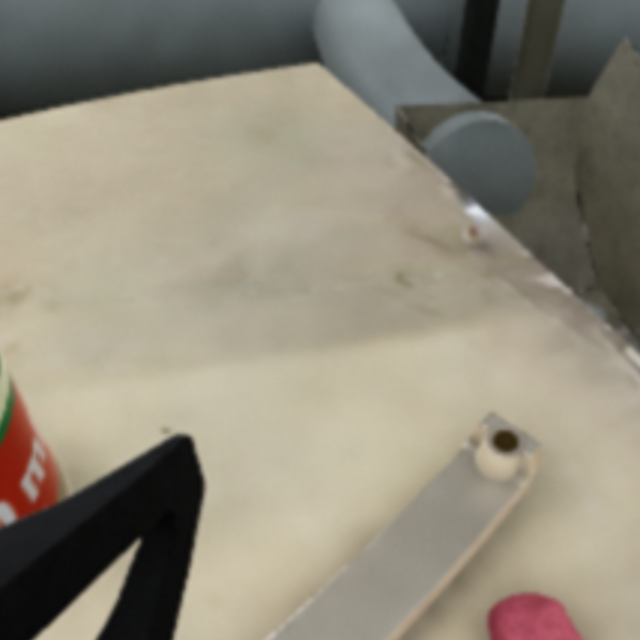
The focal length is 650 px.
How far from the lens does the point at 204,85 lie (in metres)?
0.482

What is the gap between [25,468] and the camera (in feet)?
0.597

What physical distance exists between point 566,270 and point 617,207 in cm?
9.1

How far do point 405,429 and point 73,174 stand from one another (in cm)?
26.9

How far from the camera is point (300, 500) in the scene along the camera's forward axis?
0.792 ft

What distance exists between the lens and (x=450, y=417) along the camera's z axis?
26.8cm

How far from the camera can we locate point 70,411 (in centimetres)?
26.7

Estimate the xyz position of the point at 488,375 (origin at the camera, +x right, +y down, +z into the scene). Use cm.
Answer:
(7.5, 2.6, 28.4)

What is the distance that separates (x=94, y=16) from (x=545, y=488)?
37.40 inches

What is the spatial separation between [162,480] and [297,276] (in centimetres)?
23.0

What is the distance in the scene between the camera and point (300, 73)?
50.0cm

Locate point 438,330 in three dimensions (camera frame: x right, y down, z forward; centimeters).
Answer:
(5.6, 0.5, 30.4)

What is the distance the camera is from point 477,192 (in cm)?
62.7

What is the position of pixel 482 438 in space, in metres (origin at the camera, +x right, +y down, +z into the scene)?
(0.059, 0.044, 0.230)

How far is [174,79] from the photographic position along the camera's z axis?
1.018 metres

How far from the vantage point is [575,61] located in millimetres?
1048
